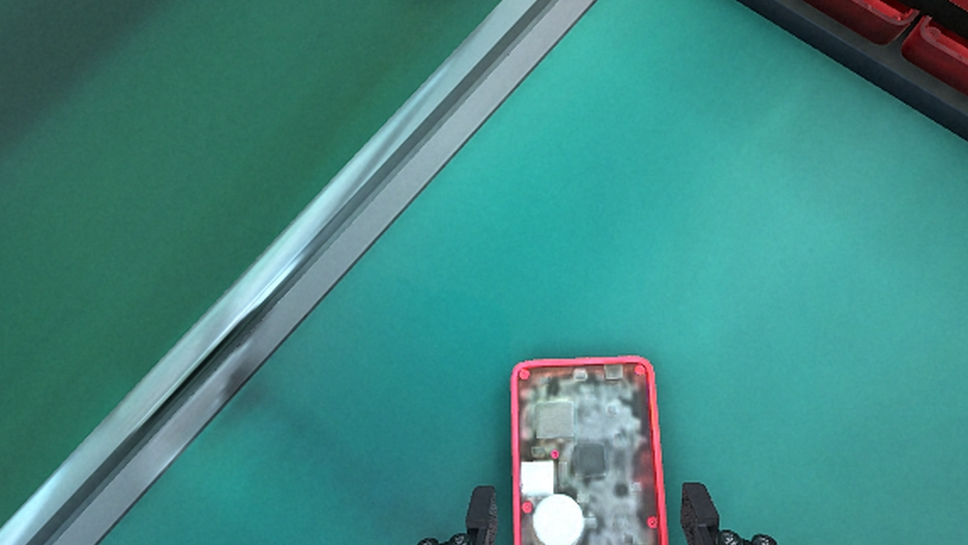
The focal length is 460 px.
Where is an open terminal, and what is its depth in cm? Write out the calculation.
Position in the image: (606, 528)
Endpoints: (512, 485), (663, 482)
Size in pixels = √((663 - 512)² + (485 - 482)²) = 151 px
Real size ≈ 6.2 cm
Distance from the camera = focal length × real size / size in pixels = 460 × 6.2 / 151 = 18.9 cm
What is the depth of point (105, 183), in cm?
25.7
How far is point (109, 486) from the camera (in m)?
0.214
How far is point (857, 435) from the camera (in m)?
0.203
